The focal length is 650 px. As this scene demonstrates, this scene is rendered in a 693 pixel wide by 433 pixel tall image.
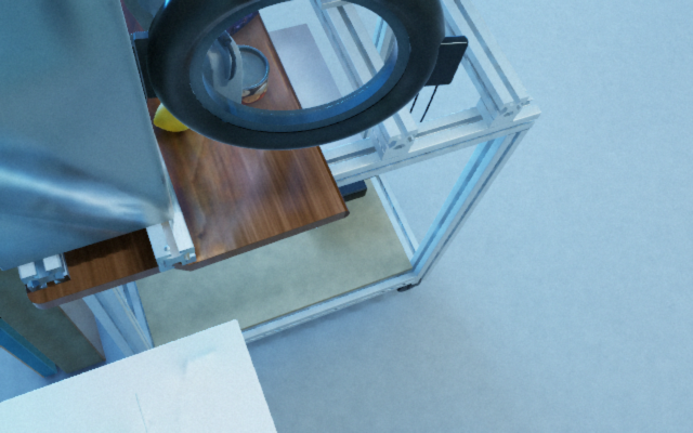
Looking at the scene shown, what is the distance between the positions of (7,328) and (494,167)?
0.828 meters

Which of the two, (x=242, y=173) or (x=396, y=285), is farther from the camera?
(x=396, y=285)

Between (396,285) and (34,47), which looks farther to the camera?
(396,285)

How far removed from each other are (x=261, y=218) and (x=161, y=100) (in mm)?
215

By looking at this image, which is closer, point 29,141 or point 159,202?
point 29,141

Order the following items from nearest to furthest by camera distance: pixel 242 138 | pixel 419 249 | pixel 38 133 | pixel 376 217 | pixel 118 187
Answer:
pixel 38 133
pixel 118 187
pixel 242 138
pixel 419 249
pixel 376 217

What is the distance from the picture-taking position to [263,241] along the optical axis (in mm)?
725

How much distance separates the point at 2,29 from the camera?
380 mm

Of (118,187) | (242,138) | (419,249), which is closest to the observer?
(118,187)

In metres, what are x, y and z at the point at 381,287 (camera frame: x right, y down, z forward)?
(0.074, 0.149, 1.373)

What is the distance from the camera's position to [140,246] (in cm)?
69.8

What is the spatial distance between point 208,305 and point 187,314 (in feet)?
0.140

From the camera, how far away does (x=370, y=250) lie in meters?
1.393

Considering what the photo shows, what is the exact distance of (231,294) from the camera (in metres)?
1.312

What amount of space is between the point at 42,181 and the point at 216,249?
0.219 metres

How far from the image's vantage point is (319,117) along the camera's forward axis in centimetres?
63.3

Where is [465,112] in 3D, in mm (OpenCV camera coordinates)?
(155, -137, 854)

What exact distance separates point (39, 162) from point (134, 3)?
0.268 metres

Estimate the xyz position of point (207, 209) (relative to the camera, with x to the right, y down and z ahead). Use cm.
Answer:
(-15.5, -0.8, 72.7)

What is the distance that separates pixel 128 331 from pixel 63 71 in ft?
2.079

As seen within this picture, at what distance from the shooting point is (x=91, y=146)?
0.509 m

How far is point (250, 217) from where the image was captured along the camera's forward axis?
0.729 meters

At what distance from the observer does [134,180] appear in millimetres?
575
